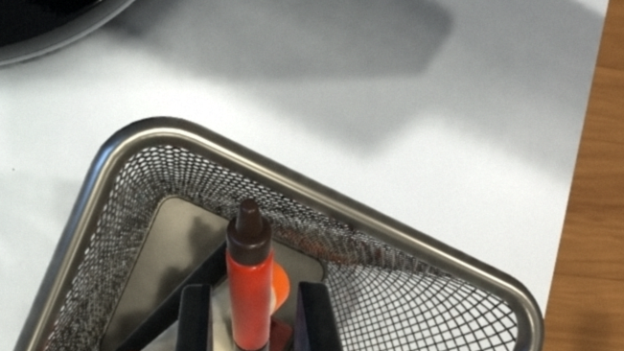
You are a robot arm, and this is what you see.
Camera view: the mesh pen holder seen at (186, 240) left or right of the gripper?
left
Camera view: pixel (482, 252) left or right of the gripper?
right
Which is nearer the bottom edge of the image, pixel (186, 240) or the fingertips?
The fingertips.
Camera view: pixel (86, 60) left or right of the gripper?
left
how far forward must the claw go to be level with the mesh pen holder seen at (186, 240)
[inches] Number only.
3.0
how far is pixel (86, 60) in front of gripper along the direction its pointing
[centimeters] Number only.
10.1
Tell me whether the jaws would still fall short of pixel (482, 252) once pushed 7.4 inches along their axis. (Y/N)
N.
